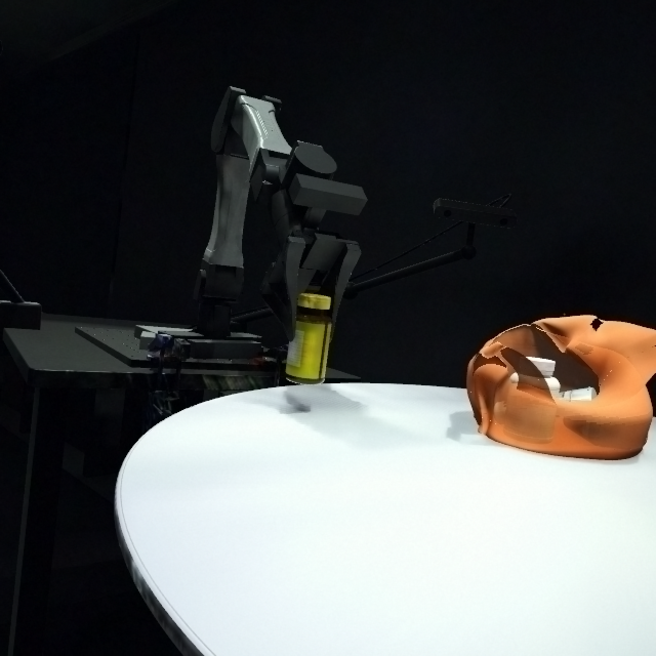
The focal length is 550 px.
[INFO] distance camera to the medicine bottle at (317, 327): 0.653 metres.
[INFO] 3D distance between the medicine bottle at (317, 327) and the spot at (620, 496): 0.354 metres.
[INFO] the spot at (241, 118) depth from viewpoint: 0.894 metres.
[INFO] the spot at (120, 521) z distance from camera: 0.338 metres.
